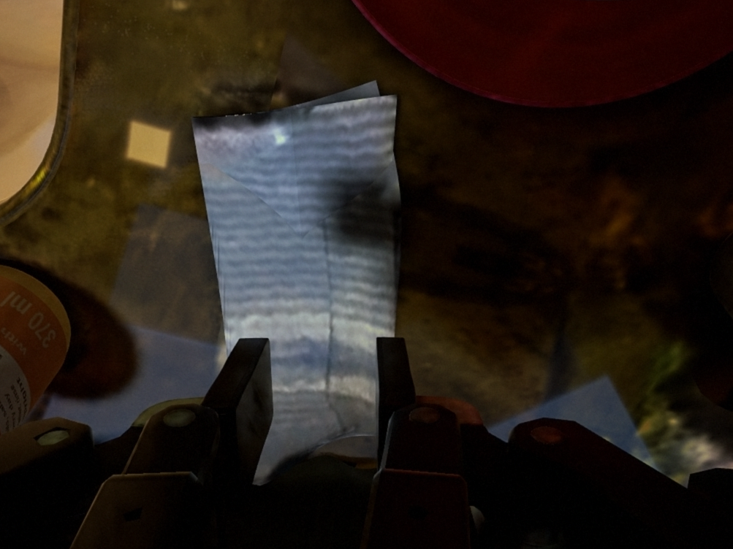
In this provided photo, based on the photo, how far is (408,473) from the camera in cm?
7.6

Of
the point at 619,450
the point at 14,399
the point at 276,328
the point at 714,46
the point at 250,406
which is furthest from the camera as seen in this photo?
the point at 276,328

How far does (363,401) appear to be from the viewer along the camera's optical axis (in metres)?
0.298

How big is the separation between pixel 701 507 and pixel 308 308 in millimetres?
208

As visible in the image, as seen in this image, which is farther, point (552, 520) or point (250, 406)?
point (250, 406)

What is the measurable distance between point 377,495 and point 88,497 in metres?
0.048

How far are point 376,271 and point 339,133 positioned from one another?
6.6cm

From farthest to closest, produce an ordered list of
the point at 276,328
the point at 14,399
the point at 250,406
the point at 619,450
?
the point at 276,328 → the point at 14,399 → the point at 250,406 → the point at 619,450

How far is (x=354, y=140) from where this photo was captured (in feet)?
0.783

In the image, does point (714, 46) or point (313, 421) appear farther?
point (313, 421)

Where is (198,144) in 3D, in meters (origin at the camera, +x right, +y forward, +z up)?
(-0.068, 0.242, 0.053)

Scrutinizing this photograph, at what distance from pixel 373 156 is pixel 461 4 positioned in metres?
0.065

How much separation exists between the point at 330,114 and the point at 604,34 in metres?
0.106

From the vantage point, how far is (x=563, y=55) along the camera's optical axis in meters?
0.224

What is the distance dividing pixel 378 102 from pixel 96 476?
178 mm

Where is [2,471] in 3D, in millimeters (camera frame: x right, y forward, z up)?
(-50, 83, -27)

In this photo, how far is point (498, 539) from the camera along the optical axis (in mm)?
94

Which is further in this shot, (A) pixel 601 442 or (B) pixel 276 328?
(B) pixel 276 328

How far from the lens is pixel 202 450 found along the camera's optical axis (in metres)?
0.089

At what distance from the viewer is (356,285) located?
0.884 feet

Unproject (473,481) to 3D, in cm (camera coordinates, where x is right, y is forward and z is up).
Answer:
(1.6, 9.1, -3.2)

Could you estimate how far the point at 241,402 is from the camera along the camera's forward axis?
0.362 ft

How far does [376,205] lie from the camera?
0.837 feet
